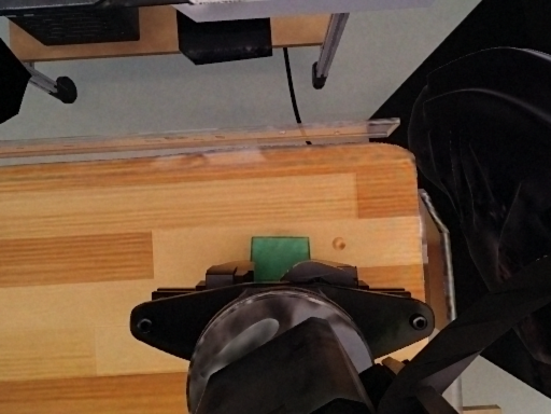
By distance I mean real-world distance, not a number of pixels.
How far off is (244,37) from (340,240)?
0.511 ft

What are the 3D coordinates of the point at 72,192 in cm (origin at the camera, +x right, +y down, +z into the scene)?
(-13.1, -0.9, 23.6)

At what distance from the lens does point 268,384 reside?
0.06m

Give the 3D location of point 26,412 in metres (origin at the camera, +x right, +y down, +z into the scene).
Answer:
(-0.159, 0.130, 0.233)

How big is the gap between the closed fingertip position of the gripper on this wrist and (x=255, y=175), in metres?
0.08

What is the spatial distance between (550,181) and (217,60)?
256 mm

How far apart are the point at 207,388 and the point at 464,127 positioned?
0.36m

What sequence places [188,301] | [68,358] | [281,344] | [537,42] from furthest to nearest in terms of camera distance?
[537,42]
[68,358]
[188,301]
[281,344]

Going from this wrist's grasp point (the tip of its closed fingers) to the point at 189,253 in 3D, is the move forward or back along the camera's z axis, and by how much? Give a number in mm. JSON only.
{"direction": "forward", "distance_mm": 48}

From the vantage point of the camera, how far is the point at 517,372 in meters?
0.41

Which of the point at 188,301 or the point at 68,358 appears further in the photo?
the point at 68,358

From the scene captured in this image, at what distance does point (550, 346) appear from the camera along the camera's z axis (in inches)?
12.24

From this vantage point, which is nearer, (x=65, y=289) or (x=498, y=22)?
(x=65, y=289)

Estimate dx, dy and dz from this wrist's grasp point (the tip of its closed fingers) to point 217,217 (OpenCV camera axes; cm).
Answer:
(-3.9, -3.0, 4.9)

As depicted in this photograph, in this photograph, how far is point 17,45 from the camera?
61.1 centimetres

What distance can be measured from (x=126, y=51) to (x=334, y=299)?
0.63m

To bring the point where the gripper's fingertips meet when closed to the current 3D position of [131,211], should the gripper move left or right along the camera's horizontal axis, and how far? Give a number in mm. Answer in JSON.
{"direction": "left", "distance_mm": 95}

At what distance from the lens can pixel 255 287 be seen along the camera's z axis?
12.1 cm

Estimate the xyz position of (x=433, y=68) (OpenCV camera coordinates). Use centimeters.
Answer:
(19.3, -16.9, 44.8)

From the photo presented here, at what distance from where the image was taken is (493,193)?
0.32 meters

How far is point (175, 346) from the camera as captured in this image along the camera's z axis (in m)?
0.12

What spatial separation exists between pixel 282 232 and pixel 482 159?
0.703 feet

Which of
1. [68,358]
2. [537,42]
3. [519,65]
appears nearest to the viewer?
[68,358]

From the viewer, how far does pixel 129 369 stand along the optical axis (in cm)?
23.4

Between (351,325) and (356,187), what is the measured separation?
16.7 centimetres

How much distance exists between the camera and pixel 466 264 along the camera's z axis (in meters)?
0.47
